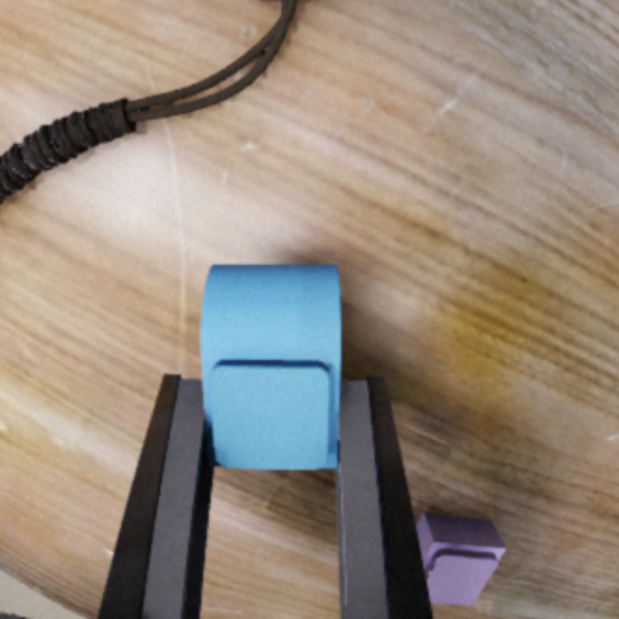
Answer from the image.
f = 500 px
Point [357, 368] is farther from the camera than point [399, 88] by 24 millimeters.
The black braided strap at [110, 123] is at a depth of 136 millimeters.
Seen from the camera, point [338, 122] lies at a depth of 147 millimeters.
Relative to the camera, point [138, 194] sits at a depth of 152 millimeters.
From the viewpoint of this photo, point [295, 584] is 195 millimeters away.
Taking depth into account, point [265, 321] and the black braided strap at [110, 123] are 81 millimeters apart.
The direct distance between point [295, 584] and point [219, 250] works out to 146 millimeters.
